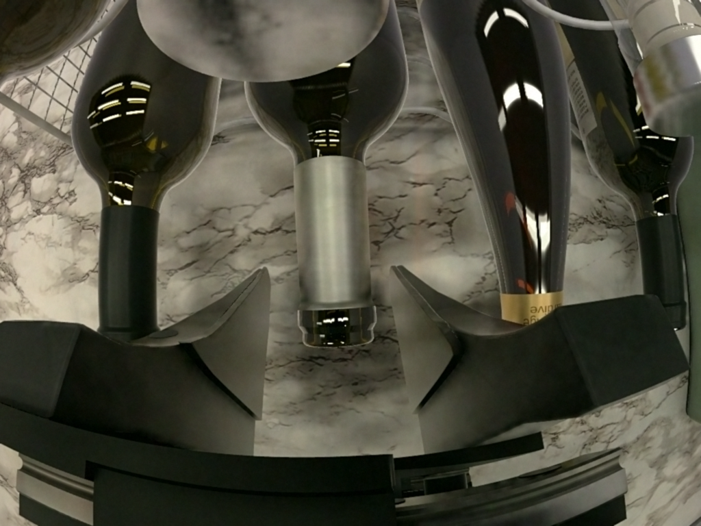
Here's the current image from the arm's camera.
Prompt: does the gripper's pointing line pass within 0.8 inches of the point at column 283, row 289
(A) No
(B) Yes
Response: A

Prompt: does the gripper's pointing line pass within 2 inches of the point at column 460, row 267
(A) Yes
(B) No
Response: B

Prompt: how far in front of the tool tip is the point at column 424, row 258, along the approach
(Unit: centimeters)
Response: 2.1 centimeters

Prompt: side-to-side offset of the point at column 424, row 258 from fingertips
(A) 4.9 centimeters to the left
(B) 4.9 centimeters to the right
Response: B

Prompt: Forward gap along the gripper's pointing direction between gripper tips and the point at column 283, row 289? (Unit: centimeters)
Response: 1.1 centimeters

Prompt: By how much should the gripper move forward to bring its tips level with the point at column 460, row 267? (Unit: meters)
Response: 0.016 meters

